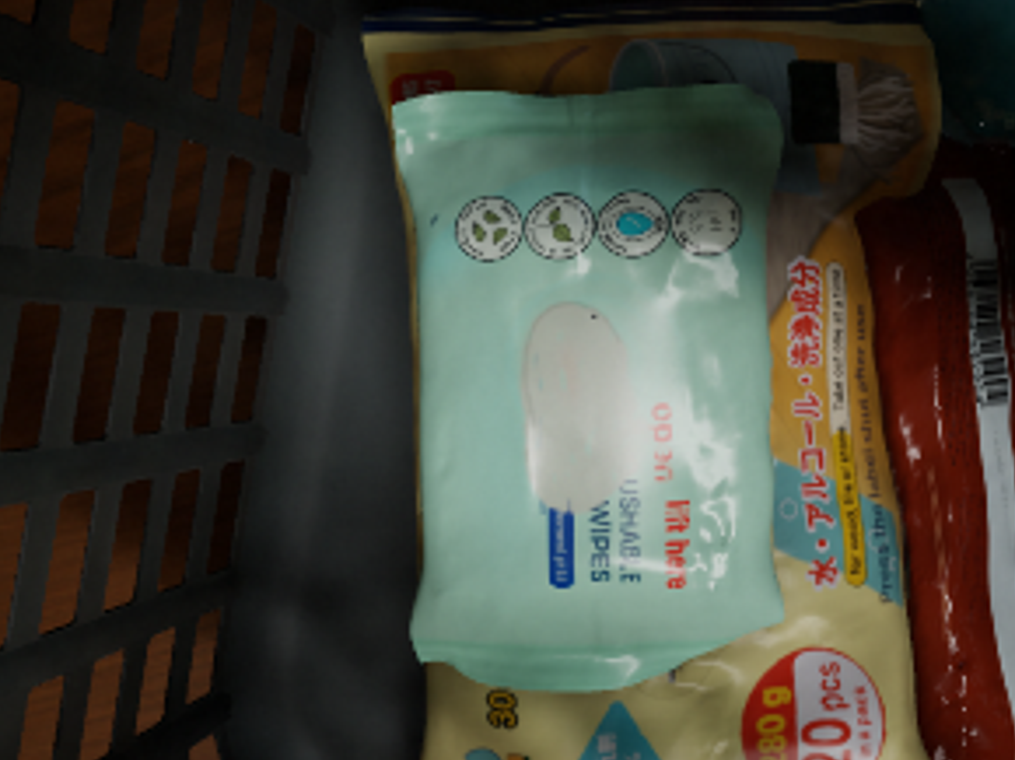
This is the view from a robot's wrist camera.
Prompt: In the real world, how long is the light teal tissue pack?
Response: around 130mm

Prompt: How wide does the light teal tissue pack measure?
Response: Approximately 74mm.

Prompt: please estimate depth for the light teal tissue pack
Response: It's about 275mm away.

